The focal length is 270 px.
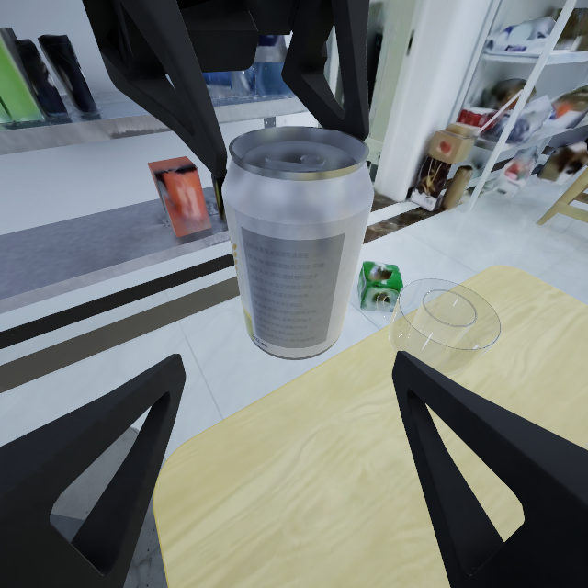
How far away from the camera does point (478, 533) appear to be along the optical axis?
0.248ft

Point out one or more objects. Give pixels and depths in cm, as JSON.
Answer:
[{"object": "beer can", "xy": [290, 206], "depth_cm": 9.3}, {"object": "orange box", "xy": [178, 200], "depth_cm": 82.9}]

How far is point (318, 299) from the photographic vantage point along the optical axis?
0.12 meters

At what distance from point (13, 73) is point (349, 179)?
816mm

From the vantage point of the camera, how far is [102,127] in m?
0.60

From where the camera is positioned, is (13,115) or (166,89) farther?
(13,115)

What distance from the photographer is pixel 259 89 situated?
2.590 ft

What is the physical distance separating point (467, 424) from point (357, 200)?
7.8 cm

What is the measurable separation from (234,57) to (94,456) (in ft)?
0.58

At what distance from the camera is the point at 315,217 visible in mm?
95

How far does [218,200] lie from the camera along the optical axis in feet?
3.01

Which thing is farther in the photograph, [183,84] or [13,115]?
[13,115]

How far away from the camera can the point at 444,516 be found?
0.256 ft

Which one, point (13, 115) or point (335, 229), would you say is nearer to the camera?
point (335, 229)

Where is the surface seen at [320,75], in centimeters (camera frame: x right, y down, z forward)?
(1.4, -11.9, 14.6)

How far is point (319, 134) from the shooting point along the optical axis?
0.12 m

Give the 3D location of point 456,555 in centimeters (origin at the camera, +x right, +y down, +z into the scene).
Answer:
(4.4, 7.1, 7.3)

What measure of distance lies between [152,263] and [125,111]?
40.3 cm
